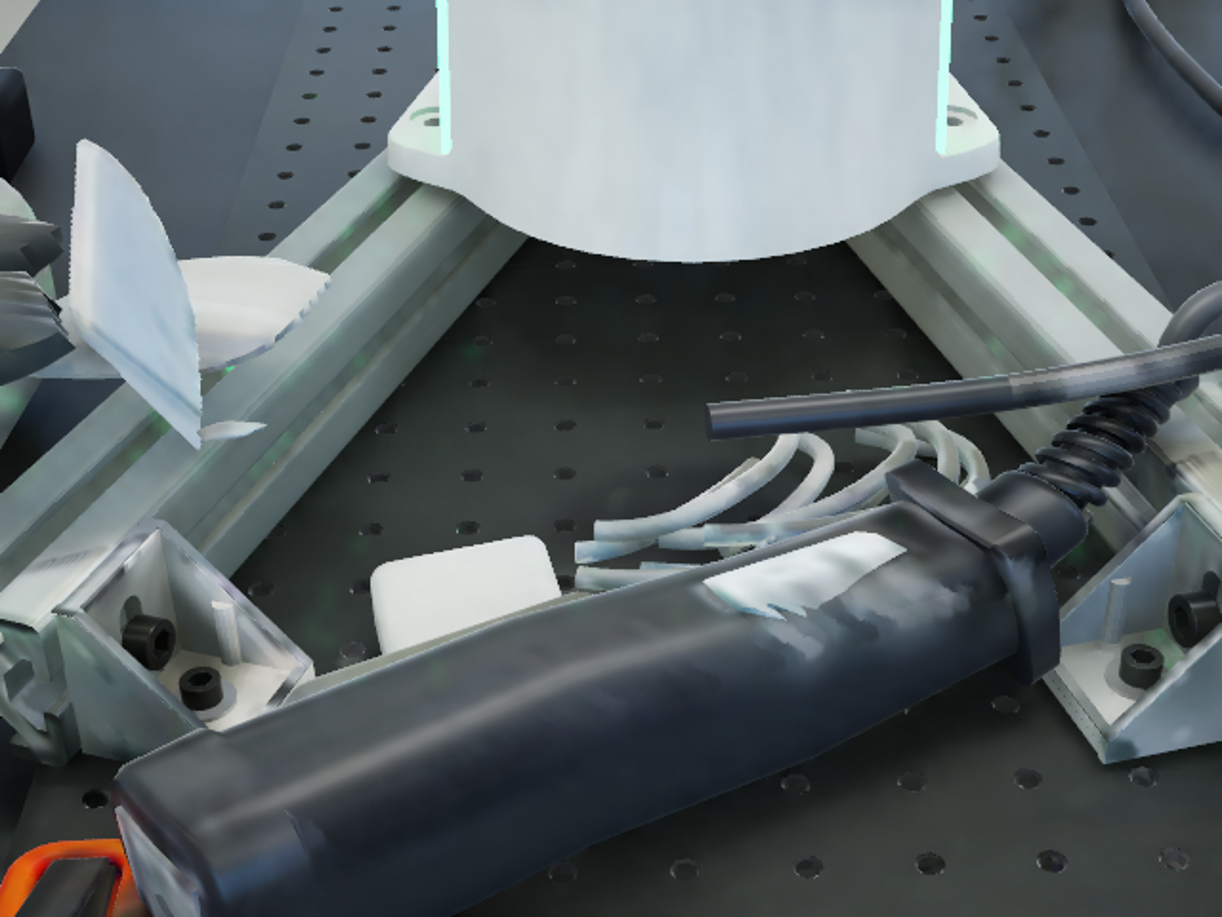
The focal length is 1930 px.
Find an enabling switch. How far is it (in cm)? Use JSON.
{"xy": [283, 816], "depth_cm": 34.4}
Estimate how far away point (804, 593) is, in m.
0.399
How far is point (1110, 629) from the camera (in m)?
0.452
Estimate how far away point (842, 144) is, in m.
0.542
